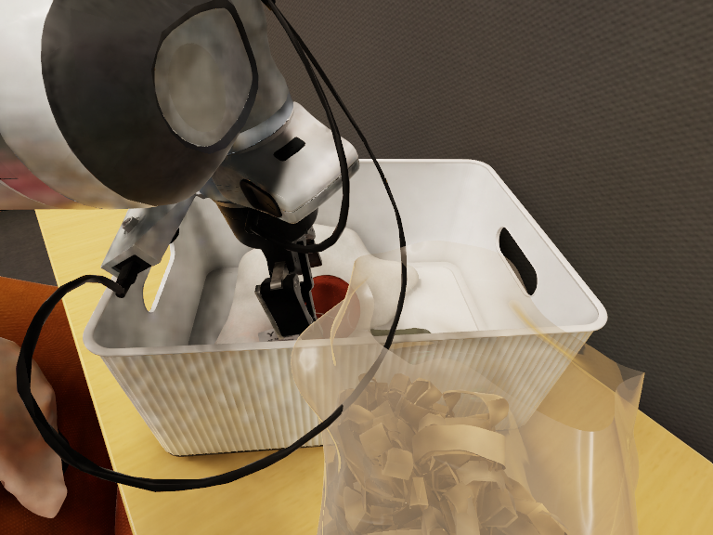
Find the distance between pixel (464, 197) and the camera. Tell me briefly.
About 548 millimeters.
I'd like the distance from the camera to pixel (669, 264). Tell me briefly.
Its depth is about 415 millimeters.
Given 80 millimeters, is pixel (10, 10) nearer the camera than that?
Nope.
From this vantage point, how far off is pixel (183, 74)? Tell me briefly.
157 millimeters or so.
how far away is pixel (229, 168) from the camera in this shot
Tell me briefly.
247 millimeters from the camera.
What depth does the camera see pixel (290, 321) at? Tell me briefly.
The camera is 334 millimeters from pixel (290, 321).
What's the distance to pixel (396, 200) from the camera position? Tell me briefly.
It's 542 millimeters away.
